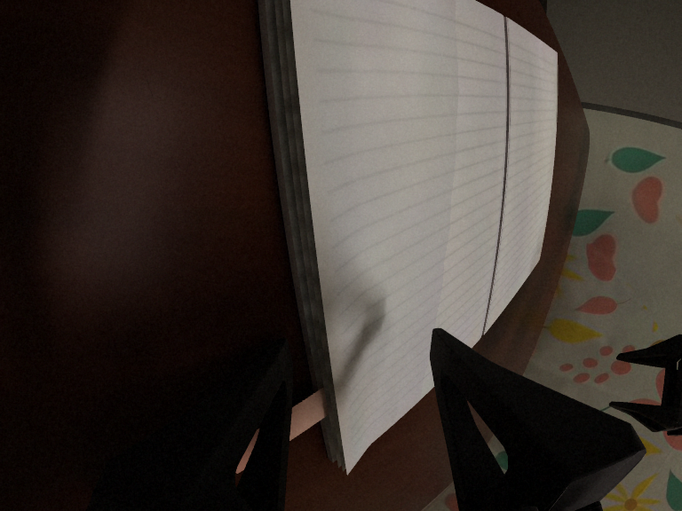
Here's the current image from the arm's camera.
Operator: Report the depth value at the white lined notebook at pixel (x=412, y=156). Say it as you would aloud.
Robot: one hundred fifteen millimetres
Operator: camera to the spot at pixel (x=479, y=370) longer than camera to the spot at pixel (x=495, y=143)?
Robot: no
Operator: How far into the scene is the spot at pixel (x=373, y=411), counting from the camera? Say it as you would aloud.
Robot: one hundred fifty-two millimetres
